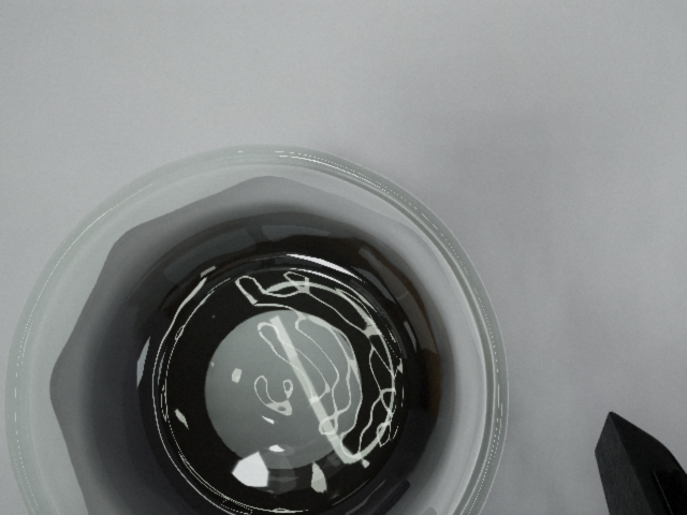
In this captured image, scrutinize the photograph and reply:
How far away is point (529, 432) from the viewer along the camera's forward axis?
159 mm

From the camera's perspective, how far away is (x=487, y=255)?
6.54 inches

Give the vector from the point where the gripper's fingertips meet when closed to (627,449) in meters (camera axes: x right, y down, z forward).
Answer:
(0.047, 0.000, -0.011)

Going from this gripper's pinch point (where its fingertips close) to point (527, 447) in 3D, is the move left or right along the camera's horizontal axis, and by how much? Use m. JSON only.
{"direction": "right", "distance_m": 0.048}

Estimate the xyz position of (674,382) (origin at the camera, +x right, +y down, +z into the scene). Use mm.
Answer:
(73, 27, 161)

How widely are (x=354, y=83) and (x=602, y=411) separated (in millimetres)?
93

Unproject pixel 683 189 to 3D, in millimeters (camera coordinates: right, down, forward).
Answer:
(78, -16, 169)

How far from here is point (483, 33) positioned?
0.579 feet

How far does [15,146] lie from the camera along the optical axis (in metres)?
0.170

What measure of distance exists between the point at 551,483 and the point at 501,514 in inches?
0.49

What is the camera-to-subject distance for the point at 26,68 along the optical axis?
174 mm

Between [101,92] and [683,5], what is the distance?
0.141 meters

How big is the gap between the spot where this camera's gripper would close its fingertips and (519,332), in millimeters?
71

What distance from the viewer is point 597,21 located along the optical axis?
17.7cm

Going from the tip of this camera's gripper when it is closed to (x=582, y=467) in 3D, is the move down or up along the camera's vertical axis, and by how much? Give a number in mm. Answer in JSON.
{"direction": "down", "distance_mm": 19}

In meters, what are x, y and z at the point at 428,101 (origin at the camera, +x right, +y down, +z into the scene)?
(0.020, -0.037, 0.173)

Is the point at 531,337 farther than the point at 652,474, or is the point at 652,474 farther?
the point at 531,337

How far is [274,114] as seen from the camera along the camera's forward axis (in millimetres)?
172

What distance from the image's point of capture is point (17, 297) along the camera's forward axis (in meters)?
0.164

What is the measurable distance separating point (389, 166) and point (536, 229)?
1.44 inches

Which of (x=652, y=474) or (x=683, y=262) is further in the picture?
(x=683, y=262)

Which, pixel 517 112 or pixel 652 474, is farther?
pixel 517 112

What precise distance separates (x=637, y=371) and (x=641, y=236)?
31 mm

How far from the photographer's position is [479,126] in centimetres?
17.2
